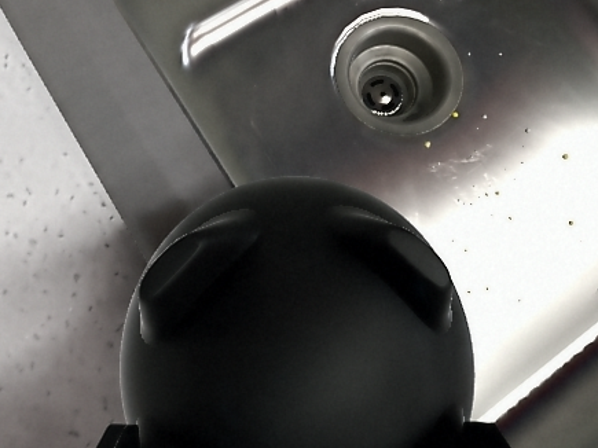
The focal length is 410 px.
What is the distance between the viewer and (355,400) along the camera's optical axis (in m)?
0.102

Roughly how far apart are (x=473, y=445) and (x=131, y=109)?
0.178m

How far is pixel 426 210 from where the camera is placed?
1.087ft

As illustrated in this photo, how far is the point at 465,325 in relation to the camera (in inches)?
5.09

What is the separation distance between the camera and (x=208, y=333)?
105 mm

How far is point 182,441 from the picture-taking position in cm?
10.6

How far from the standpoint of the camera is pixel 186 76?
0.308 meters

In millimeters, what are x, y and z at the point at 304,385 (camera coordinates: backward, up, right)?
(-100, -36, 1)

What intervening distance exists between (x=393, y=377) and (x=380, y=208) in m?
0.051

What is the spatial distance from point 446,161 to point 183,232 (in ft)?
0.872

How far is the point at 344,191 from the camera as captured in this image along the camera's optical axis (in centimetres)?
13.5

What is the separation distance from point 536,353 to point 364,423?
0.939 feet

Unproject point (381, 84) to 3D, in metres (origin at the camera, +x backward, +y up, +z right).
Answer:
(-0.390, 0.141, 0.082)

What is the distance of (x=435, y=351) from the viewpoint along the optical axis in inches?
4.42

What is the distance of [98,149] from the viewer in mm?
180

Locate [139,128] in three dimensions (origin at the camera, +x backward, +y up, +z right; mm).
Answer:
(-183, 46, -75)

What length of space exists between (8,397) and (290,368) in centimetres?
14.7
